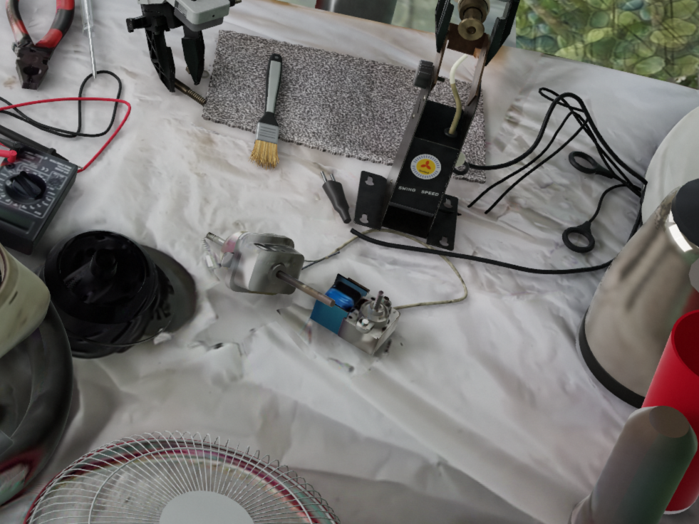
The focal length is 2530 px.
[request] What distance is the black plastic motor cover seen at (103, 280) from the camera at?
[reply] Roughly 2.54 m
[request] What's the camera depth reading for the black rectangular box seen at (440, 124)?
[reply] Roughly 2.69 m
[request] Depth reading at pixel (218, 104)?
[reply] Roughly 2.81 m
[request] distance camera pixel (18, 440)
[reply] Roughly 2.36 m
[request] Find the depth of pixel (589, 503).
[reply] Roughly 2.48 m
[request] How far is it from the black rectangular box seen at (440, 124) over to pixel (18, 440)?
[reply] Roughly 0.61 m
